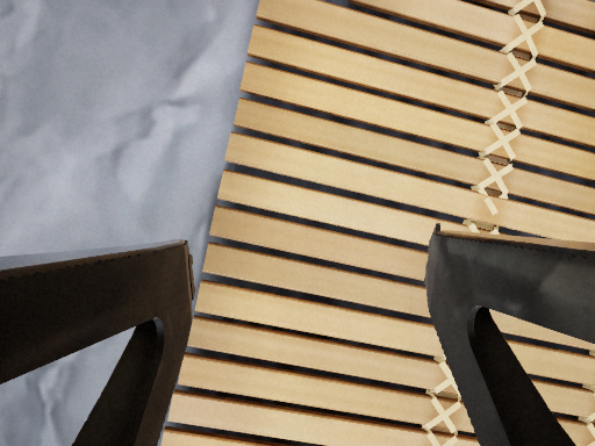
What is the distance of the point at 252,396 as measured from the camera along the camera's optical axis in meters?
0.169

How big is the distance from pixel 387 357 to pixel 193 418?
93 mm

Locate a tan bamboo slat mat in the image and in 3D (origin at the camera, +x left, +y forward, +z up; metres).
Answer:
(524, 23), at (-0.108, 0.176, 0.095)

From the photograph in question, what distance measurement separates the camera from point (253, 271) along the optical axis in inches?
6.60

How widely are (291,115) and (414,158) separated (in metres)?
0.061

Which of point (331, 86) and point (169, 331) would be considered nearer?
point (169, 331)

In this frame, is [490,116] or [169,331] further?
[490,116]

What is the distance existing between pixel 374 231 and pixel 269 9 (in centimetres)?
11.2

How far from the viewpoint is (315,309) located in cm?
17.0

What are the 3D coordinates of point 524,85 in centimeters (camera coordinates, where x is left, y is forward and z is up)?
(-10.8, 17.5, 6.5)

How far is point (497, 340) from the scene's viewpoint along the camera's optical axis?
0.197 feet

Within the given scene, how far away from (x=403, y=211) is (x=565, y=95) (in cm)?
9.7

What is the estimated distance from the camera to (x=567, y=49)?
0.177m

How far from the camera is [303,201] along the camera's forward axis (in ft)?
0.556

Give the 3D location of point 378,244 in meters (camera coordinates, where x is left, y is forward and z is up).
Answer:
(-0.038, 0.172, -0.010)

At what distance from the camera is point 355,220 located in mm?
171

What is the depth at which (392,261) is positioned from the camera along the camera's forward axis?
0.566 ft
